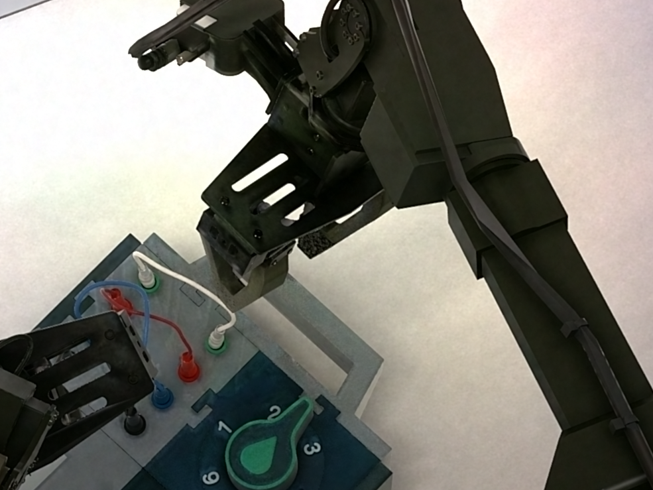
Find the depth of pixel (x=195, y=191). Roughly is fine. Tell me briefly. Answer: About 6 ft from the camera.
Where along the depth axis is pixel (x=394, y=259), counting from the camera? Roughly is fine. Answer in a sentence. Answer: The camera is 6 ft from pixel (x=394, y=259).
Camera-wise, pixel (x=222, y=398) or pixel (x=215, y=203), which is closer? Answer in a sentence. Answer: Pixel (x=215, y=203) is closest.
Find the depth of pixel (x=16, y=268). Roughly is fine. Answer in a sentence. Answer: The camera is 6 ft from pixel (x=16, y=268).
